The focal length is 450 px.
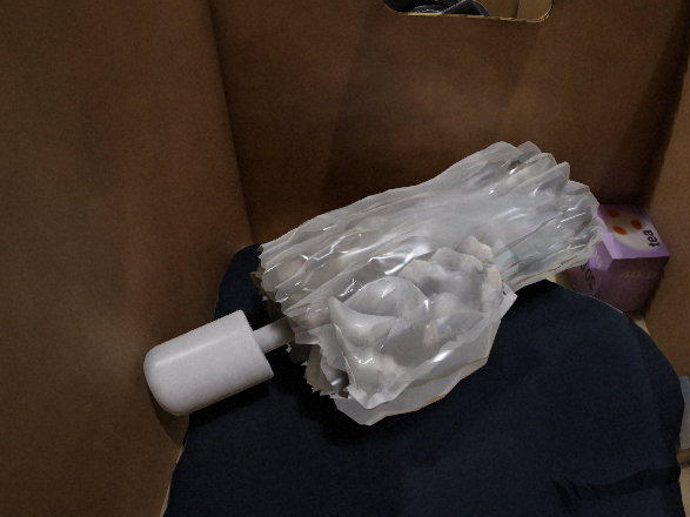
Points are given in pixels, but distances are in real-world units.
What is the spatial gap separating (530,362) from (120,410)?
0.658 ft

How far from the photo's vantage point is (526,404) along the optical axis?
0.201 metres

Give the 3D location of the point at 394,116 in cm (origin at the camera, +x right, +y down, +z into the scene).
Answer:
(3.2, -9.0, 27.3)

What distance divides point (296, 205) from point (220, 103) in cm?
9.7

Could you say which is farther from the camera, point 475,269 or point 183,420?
point 183,420

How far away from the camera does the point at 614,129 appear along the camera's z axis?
259 millimetres

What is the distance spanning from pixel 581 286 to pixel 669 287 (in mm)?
67

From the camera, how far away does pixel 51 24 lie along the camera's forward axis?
0.108 m

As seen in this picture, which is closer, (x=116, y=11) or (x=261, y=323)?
(x=116, y=11)

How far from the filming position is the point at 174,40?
0.193 meters

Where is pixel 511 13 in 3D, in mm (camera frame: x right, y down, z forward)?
(394, -554, 872)

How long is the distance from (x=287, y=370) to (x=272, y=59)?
0.593 ft

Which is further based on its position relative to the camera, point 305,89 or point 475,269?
point 305,89

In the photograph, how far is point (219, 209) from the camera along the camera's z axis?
0.907ft

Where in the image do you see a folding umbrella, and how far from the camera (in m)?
[386,302], 0.177 m

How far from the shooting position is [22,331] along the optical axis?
11.2 centimetres

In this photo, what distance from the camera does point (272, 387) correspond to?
8.73 inches

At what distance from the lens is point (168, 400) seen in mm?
181
